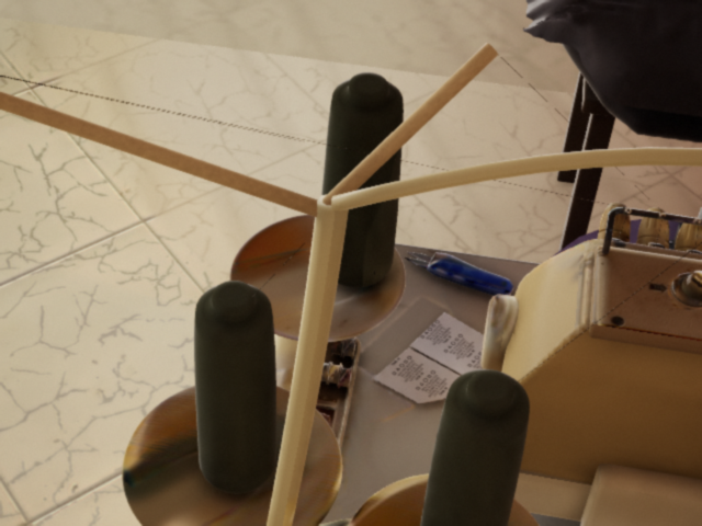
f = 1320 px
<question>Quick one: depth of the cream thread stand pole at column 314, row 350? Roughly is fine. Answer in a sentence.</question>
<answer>The camera is 67 centimetres from the cream thread stand pole at column 314, row 350.</answer>
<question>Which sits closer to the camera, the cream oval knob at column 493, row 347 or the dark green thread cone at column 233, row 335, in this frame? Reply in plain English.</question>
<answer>The dark green thread cone, by the look of it.</answer>
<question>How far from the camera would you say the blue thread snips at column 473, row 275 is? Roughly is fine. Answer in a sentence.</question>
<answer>That's 124 centimetres.</answer>
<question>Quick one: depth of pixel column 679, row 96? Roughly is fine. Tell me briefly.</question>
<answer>Estimated at 179 centimetres.</answer>
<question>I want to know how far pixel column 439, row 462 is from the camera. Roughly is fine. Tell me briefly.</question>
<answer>Roughly 72 centimetres from the viewpoint.</answer>
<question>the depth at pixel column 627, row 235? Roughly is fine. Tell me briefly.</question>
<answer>Roughly 105 centimetres.</answer>
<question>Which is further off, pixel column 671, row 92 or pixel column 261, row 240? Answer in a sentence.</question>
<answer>Pixel column 671, row 92 is more distant.</answer>
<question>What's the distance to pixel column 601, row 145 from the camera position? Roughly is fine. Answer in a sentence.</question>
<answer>It's roughly 204 centimetres from the lens.</answer>
